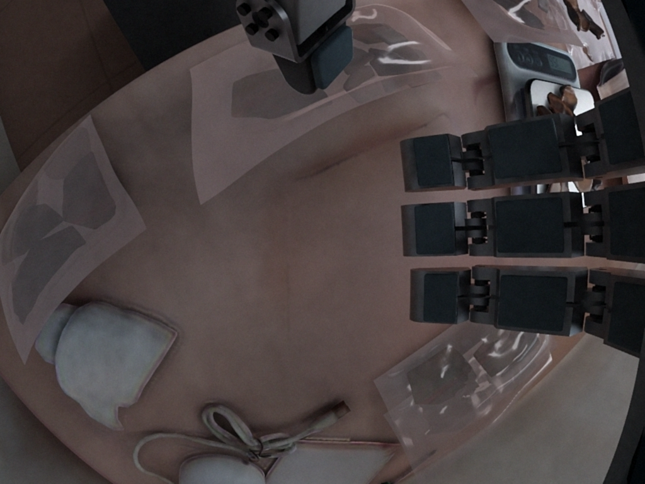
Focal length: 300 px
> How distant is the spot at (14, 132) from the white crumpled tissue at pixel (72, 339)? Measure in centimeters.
95.7 cm
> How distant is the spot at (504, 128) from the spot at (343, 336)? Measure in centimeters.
18.6 cm
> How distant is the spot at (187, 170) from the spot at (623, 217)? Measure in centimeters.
22.0 cm
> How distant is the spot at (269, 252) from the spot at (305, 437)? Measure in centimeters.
19.3 cm
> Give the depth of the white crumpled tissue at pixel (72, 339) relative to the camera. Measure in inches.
5.7 in
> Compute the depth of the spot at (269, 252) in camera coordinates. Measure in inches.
8.0 in
